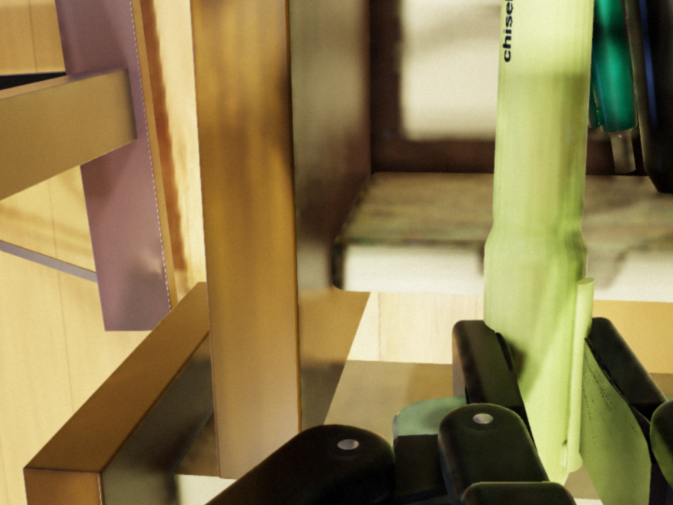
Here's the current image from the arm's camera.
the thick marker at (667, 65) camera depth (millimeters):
218
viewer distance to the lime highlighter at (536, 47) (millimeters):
142
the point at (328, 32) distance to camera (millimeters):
186
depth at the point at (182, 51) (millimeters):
1247
